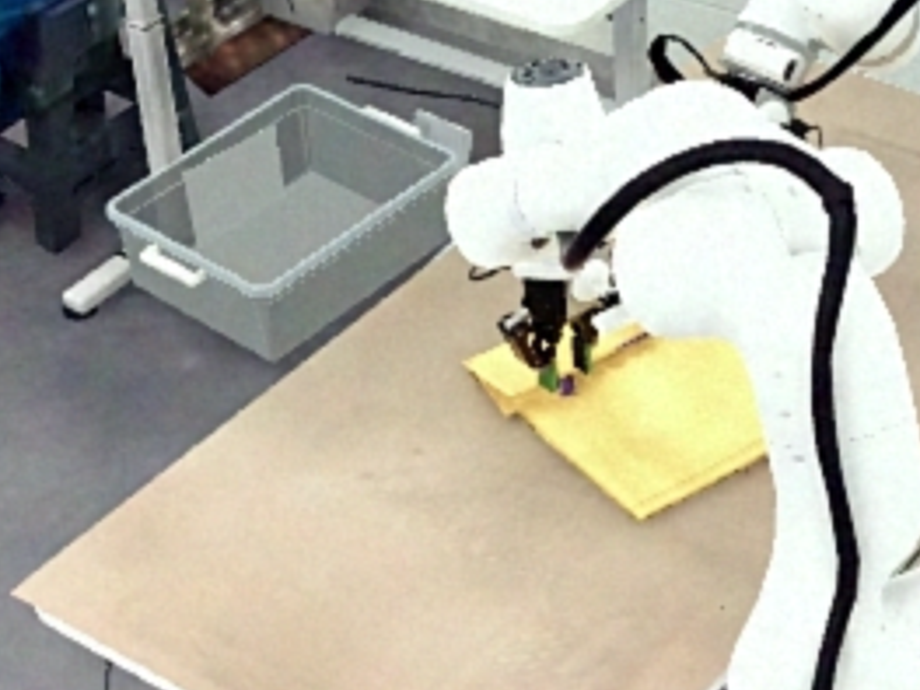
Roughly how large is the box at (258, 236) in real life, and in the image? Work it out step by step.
Real span ≈ 51.4 cm
Edge pixels: (163, 300), (419, 129)
Span in the image = √((419 - 163)² + (300 - 129)²) = 308 px
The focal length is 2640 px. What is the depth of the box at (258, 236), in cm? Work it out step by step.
Depth = focal length · real span / span in the image = 2640 · 51.4 / 308 = 440.6 cm
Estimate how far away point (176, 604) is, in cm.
242.4
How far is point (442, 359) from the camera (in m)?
2.689
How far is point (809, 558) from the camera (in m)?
1.908
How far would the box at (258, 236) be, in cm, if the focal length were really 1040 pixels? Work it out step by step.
Depth = focal length · real span / span in the image = 1040 · 51.4 / 308 = 173.6 cm
